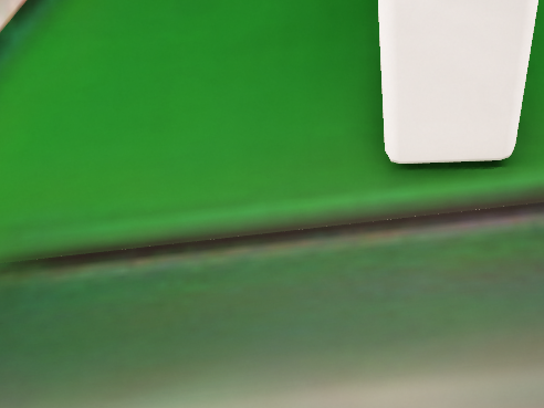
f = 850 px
<question>Check whether the spot at pixel (210, 14) lies at a greater depth than the spot at pixel (438, 279). (yes/no)</question>
<answer>Yes.</answer>
<question>Check whether the spot at pixel (296, 48) lies at a greater depth than the spot at pixel (229, 250). (yes/no)</question>
<answer>Yes.</answer>
<question>What distance is the spot at pixel (233, 219) from the camera at?</question>
<answer>6.9 in.</answer>
<question>How much distance separates the camera from the spot at pixel (150, 296)?</question>
<answer>6.5 in.</answer>
